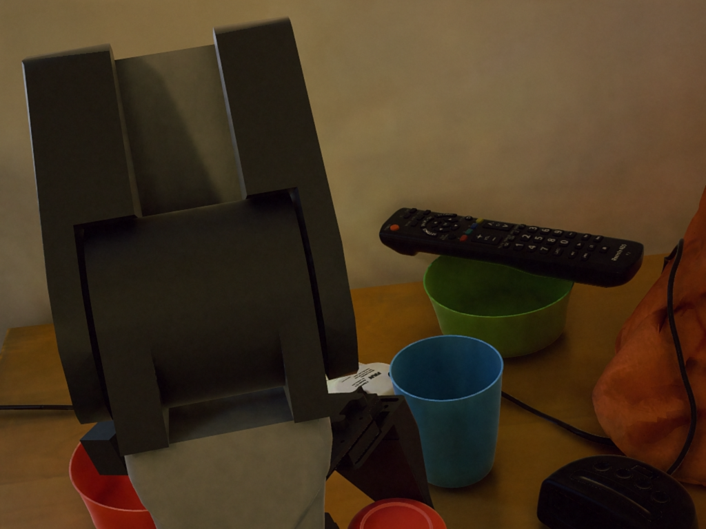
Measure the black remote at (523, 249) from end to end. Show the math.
True span ≈ 21.5 cm
Endpoints: (381, 227), (640, 267)
Apparent span = sqrt((640 - 381)^2 + (267 - 227)^2) = 262 px
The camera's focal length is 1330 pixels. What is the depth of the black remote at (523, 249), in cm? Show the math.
Distance from the camera = focal length * true span / apparent span = 1330 * 21.5 / 262 = 109.1 cm
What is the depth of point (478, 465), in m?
0.897
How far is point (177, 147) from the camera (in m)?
0.462
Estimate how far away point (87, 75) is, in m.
0.432
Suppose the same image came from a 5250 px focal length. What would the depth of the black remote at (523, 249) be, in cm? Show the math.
Distance from the camera = focal length * true span / apparent span = 5250 * 21.5 / 262 = 430.8 cm
